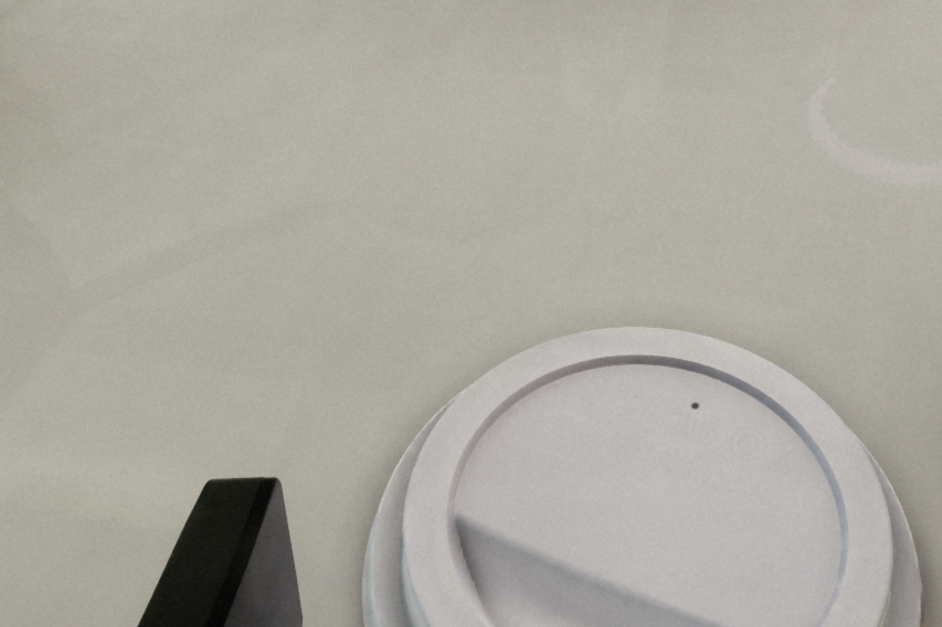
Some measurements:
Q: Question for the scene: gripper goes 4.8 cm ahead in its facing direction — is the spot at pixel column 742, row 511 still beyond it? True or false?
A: false
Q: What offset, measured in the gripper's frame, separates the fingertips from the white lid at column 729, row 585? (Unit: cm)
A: right by 1 cm, down by 4 cm, forward by 2 cm
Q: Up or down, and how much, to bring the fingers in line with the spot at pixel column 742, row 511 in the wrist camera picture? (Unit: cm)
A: down by 3 cm
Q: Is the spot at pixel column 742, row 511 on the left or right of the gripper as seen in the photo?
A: right
